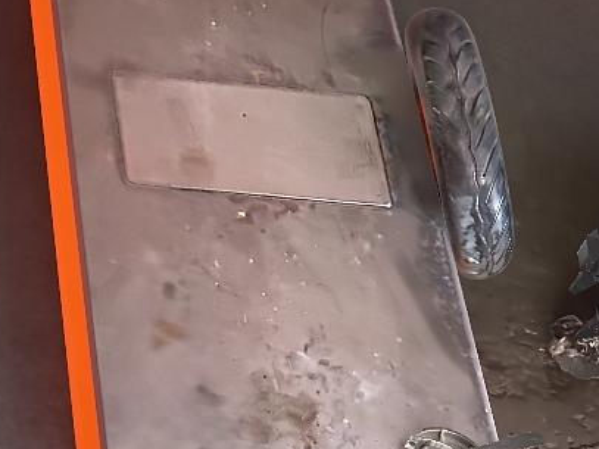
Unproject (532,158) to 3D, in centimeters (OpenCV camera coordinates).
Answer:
(37.3, -10.6, 439.3)

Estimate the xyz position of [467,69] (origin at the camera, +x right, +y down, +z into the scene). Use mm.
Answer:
(239, -220, 3891)

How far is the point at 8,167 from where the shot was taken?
13.273 feet

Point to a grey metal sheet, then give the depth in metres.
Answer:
(264,156), 3.929 metres

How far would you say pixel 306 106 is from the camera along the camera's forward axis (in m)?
4.033

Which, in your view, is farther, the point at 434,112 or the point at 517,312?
the point at 517,312

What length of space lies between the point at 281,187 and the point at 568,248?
0.586 m

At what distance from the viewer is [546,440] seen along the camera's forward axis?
12.985ft

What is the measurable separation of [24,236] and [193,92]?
1.061 feet

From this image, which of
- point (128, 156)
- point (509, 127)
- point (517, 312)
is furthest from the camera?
point (509, 127)

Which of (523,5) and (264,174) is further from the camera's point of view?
(523,5)

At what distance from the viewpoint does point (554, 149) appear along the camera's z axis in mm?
4424

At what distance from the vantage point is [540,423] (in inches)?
156.71

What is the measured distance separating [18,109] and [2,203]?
209 mm

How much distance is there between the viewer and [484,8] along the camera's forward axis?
182.61 inches

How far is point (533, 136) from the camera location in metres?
4.433

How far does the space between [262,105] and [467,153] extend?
0.335 meters

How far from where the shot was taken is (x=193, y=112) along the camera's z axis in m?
3.954

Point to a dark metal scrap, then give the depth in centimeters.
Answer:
(564,346), 407.1 centimeters
